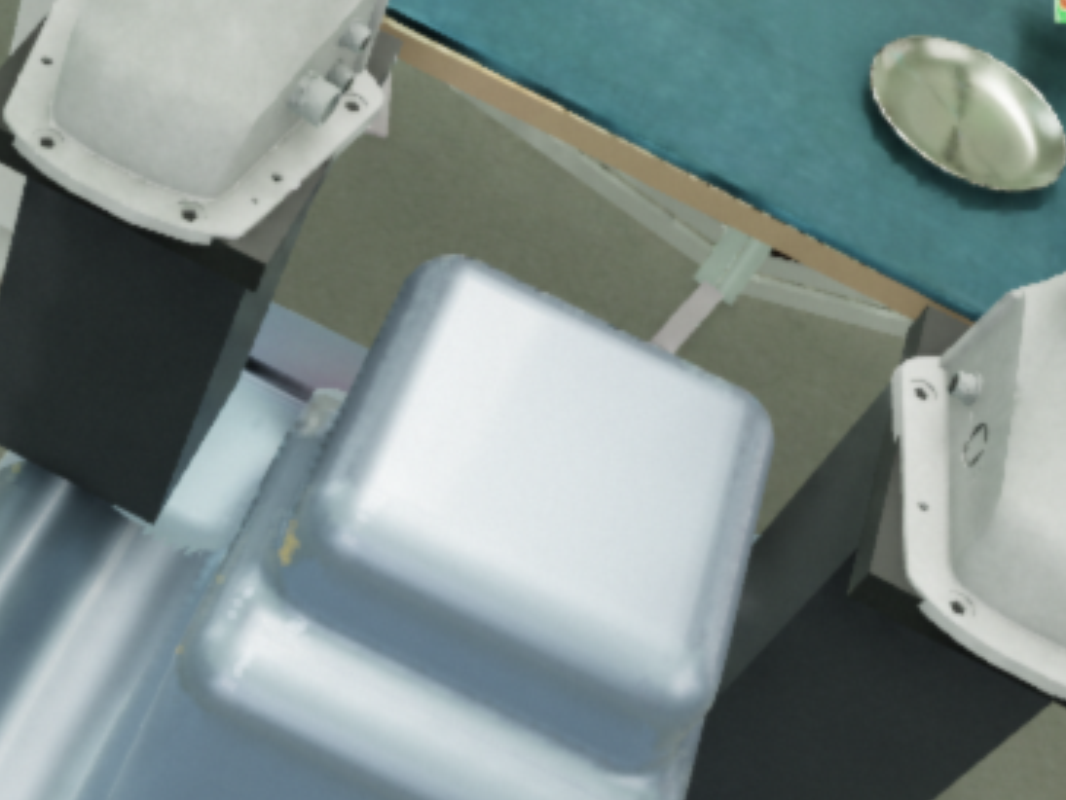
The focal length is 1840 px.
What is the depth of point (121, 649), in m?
1.176
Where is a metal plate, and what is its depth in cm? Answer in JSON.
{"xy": [971, 127], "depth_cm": 118.6}
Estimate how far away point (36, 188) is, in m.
1.046
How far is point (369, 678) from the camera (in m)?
0.854
